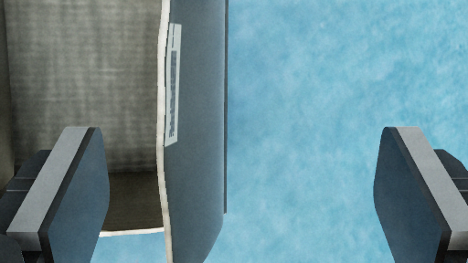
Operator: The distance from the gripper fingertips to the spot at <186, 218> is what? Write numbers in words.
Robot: Four centimetres
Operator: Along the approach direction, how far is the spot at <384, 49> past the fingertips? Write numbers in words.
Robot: Twenty-one centimetres
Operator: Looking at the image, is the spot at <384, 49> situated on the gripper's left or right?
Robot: Right
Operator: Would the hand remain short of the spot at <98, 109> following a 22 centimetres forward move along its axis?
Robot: No
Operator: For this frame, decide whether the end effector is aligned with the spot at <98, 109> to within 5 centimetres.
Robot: No
